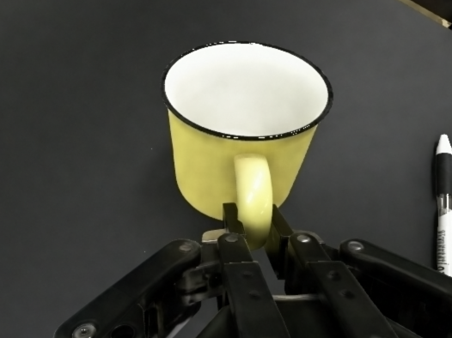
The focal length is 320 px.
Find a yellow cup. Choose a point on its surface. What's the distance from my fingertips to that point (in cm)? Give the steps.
Where the fingertips would meet: at (247, 220), depth ≈ 17.2 cm
Yellow cup: at (253, 160), depth ≈ 15.3 cm
Forward = object depth − fingertip depth = 15.3 − 17.2 = -1.9 cm
Right of the fingertips ≈ 0.0 cm
Down from the fingertips ≈ -3.2 cm
Total distance = √(forward² + right² + down²) = √((-1.9)² + 0.0² + (-3.2)²) = 3.7 cm
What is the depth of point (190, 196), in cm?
21.0
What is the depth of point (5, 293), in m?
0.23
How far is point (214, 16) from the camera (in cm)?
33.6
